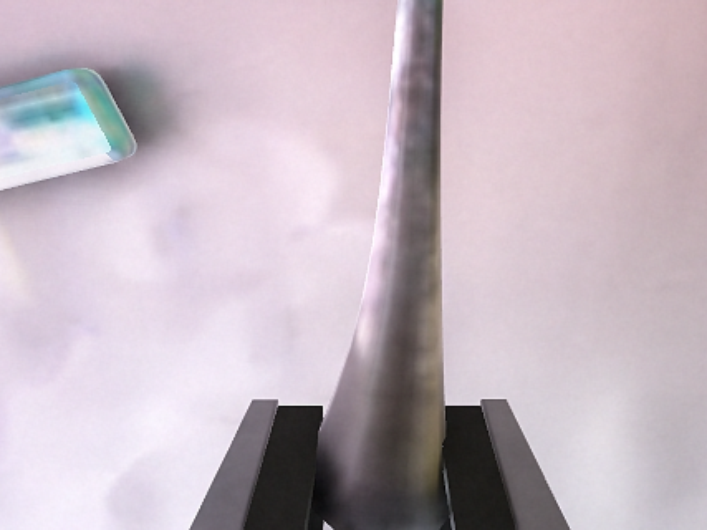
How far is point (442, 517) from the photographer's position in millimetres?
102

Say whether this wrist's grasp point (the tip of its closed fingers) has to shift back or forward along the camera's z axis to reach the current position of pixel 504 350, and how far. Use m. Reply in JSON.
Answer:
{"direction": "forward", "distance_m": 0.056}

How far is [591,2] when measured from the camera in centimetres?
14.6

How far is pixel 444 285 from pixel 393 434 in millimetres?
74

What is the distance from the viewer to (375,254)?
3.93 inches

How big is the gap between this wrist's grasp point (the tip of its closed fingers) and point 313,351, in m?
0.059

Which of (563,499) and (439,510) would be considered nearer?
(439,510)

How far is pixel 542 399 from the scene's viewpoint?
0.175 metres

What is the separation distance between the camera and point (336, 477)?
9.8 cm

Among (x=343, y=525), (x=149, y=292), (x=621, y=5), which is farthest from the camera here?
(x=149, y=292)

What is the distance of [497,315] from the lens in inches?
6.61

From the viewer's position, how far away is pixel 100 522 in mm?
187

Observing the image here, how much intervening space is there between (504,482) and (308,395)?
0.292 feet

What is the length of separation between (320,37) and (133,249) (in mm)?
66

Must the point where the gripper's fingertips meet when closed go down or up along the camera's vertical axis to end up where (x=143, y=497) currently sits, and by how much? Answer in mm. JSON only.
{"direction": "down", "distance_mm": 29}

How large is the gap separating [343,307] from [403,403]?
72mm

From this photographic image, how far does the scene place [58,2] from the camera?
0.483 ft

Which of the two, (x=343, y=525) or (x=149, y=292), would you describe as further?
(x=149, y=292)

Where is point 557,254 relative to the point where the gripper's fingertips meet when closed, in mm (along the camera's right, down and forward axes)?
(45, -36, 48)

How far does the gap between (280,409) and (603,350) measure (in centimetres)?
9.5

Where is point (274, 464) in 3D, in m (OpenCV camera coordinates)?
(-0.011, 0.029, 0.098)

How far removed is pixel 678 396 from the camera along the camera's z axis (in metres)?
0.174

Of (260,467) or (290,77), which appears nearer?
(260,467)

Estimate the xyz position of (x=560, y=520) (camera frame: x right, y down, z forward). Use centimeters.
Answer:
(2.6, 3.2, 8.4)

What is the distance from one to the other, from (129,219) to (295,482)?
0.297 feet

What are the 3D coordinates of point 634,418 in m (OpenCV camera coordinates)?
(0.074, 0.040, 0.176)

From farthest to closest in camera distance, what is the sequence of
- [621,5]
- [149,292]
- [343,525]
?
[149,292]
[621,5]
[343,525]
